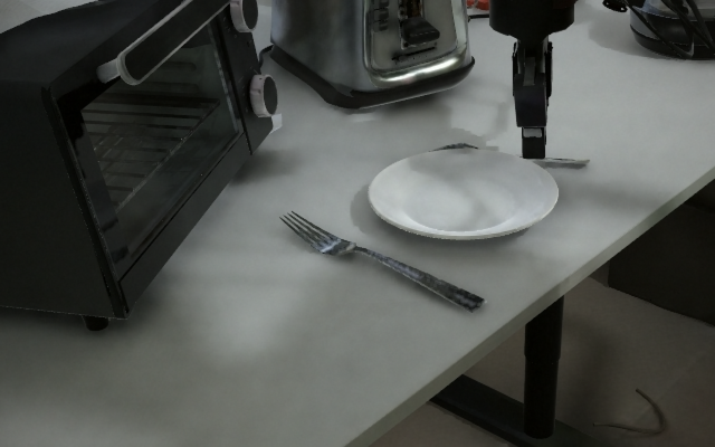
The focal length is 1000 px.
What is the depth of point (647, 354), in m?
1.92
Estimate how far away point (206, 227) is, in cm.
90.9
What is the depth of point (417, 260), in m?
0.84
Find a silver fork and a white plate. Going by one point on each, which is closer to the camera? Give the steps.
Silver fork: pixel (454, 296), depth ≈ 78.2 cm
White plate: pixel (404, 196), depth ≈ 93.4 cm
Comparison: 78.2 < 93.4
Closer: silver fork
